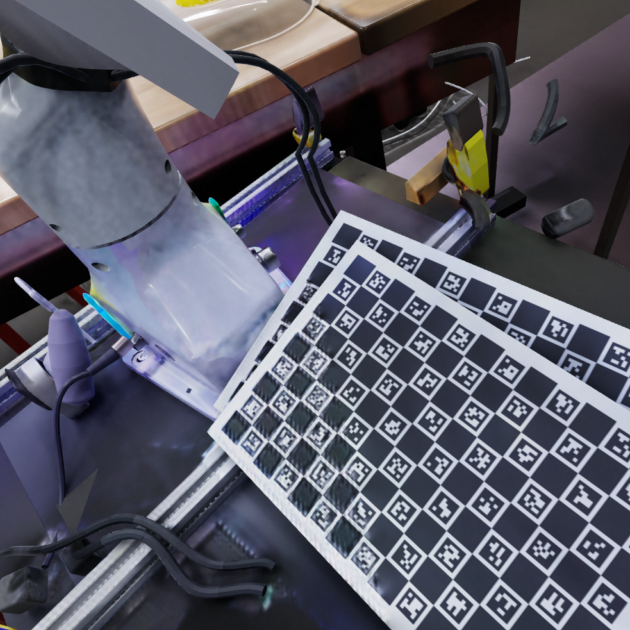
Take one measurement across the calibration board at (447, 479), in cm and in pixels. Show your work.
Real size: about 24.5 cm
Edge pixels: (361, 597), (574, 307)
Size in pixels = sqrt((574 - 361)^2 + (597 - 307)^2) = 360 px
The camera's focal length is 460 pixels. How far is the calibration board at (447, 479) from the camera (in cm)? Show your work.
Distance from the camera = focal length * real size / size in pixels = 460 * 24.5 / 360 = 31.3 cm
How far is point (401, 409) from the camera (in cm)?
33.1
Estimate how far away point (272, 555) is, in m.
0.35
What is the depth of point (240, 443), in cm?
36.5
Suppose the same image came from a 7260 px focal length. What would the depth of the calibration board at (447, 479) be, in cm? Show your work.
Distance from the camera = focal length * real size / size in pixels = 7260 * 24.5 / 360 = 494.1 cm
